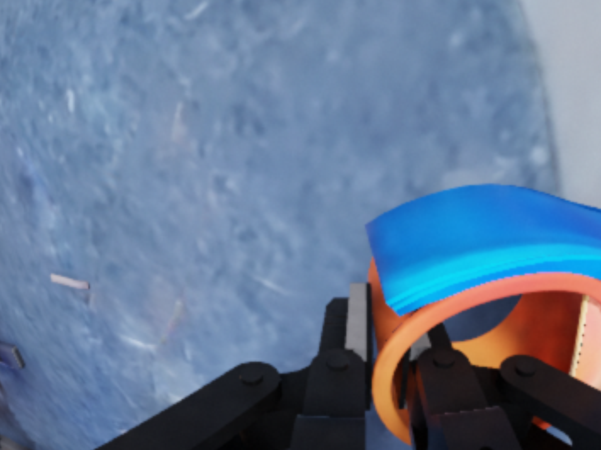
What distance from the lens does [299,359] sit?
0.274 m

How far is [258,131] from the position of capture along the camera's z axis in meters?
0.213

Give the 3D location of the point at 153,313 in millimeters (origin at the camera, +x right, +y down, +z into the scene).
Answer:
(-115, 69, 278)

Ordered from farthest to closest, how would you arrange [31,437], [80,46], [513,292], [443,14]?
[31,437], [80,46], [443,14], [513,292]

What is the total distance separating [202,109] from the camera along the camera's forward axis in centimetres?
21.3

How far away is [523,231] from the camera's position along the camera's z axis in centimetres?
8.6

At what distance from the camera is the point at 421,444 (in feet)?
0.253

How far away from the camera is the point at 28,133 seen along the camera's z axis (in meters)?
0.240

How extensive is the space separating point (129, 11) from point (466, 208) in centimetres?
22.1

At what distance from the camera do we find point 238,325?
0.270 meters

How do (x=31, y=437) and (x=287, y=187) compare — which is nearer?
(x=287, y=187)

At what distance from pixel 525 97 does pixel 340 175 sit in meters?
0.119

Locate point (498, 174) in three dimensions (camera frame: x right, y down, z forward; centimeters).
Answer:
(11.6, -2.9, 20.2)

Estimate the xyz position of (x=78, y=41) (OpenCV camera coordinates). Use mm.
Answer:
(-152, -116, 206)

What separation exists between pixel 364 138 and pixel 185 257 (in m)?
0.144

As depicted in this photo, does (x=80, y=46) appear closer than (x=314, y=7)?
No

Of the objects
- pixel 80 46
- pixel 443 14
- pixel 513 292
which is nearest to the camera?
pixel 513 292

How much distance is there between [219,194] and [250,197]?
0.066 feet

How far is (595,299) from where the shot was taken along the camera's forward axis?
7.4cm

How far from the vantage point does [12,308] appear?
1.015ft

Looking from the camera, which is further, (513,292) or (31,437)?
(31,437)

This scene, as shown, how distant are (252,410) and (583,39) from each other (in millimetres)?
261
